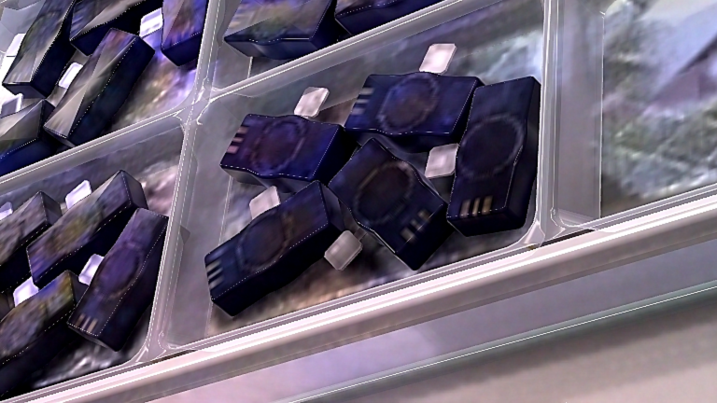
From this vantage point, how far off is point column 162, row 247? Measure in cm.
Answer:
41.4 cm
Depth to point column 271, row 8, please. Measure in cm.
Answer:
43.5 cm
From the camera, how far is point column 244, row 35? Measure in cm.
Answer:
43.6 cm
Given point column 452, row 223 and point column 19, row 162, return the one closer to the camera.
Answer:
point column 452, row 223
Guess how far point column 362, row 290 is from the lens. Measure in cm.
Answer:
37.4 cm
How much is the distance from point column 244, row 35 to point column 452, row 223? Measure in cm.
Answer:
10.0 cm
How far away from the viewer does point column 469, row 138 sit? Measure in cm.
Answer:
36.8 cm
